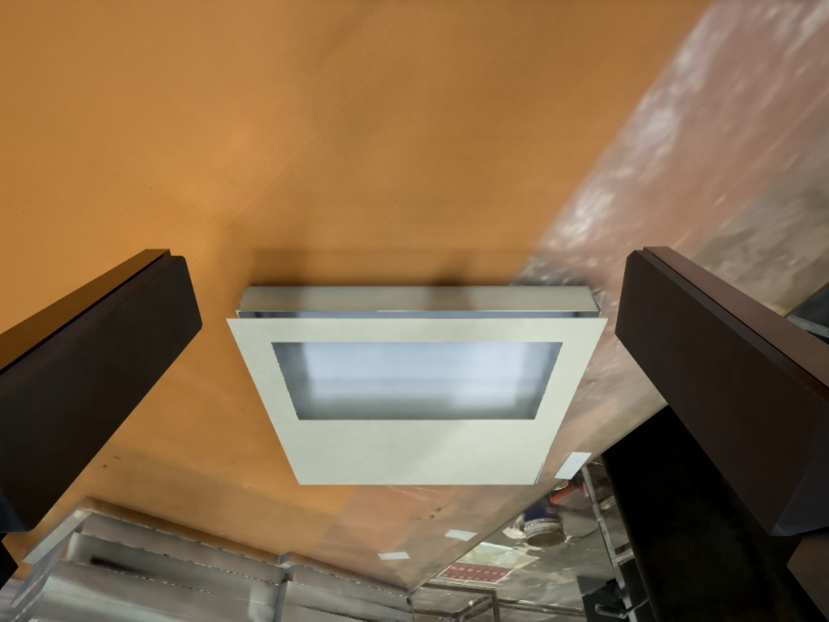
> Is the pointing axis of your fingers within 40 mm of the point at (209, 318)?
no
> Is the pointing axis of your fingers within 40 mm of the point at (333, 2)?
no
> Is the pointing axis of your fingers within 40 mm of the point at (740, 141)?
no
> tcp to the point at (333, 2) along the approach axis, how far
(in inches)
about 2.5 in
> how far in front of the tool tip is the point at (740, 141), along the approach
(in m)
about 0.072 m
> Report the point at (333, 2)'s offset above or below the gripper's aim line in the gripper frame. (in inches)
up 1.9 in
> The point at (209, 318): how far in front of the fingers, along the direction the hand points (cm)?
about 8.9 cm
